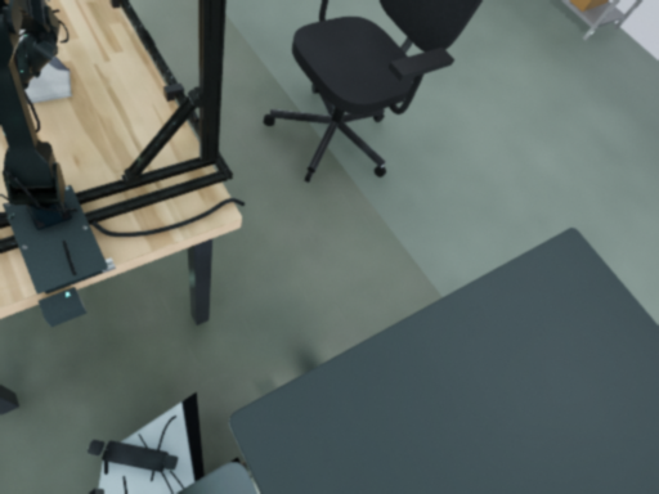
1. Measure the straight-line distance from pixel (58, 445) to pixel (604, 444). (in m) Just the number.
1.49
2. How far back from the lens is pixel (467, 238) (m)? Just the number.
2.15
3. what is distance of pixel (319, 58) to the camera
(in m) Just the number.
1.78
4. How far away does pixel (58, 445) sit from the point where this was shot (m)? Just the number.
1.36
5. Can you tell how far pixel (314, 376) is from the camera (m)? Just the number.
0.92
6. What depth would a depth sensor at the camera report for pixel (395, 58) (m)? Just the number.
1.90
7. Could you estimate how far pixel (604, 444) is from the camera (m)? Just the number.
1.00
